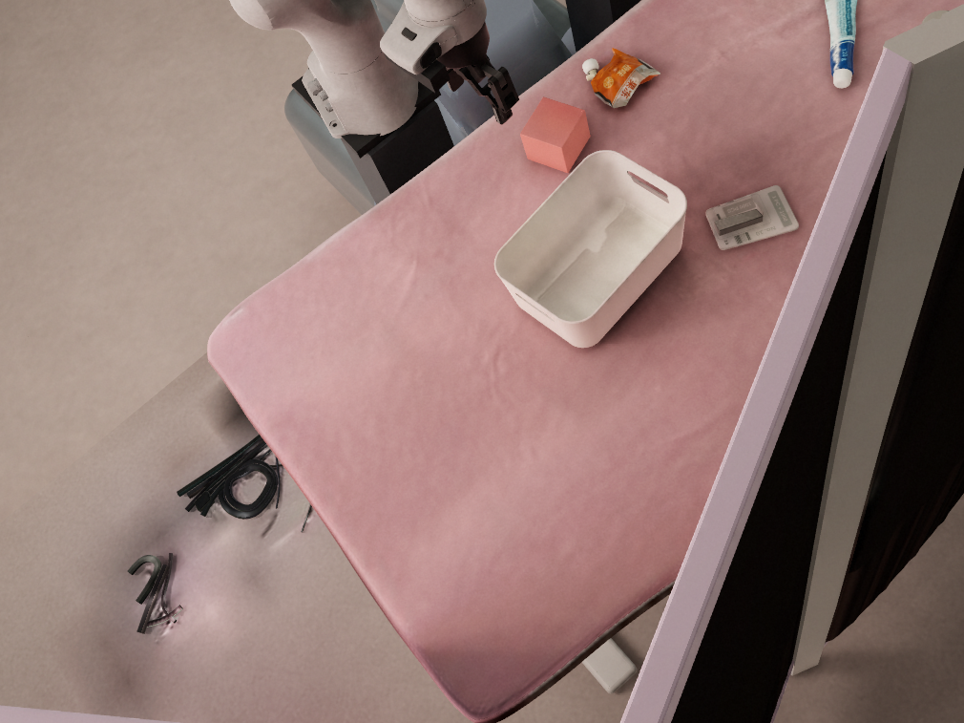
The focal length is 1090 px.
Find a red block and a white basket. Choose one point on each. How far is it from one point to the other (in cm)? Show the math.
Red block: at (545, 145), depth ~ 161.4 cm
White basket: at (605, 233), depth ~ 158.7 cm
Offset in the image plane ~ 15.7 cm
Depth offset = 161.4 - 158.7 = 2.7 cm
Straight-line distance = sqrt(offset in the image plane**2 + depth offset**2) = sqrt(15.7**2 + 2.7**2) = 15.9 cm
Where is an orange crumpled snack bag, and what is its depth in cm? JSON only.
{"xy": [616, 76], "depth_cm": 166.9}
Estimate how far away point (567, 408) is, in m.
1.484
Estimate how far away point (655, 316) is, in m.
1.510
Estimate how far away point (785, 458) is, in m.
0.572
